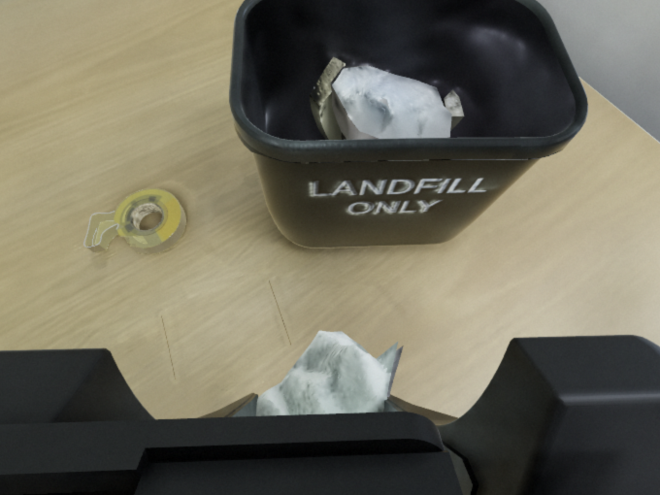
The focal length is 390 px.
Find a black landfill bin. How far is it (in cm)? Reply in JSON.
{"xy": [512, 126], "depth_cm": 27.3}
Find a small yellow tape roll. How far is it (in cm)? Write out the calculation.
Position in the image: (115, 224)
Edge pixels: (89, 220), (186, 221)
Span in pixels = √((186 - 89)² + (221 - 220)²) = 97 px
Actual span ≈ 7.7 cm
Depth = focal length × actual span / span in pixels = 390 × 7.7 / 97 = 31.0 cm
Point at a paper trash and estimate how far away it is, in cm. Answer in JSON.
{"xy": [325, 112], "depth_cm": 28.2}
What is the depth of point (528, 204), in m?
0.373
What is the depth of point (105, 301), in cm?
31.3
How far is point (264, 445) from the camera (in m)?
0.037
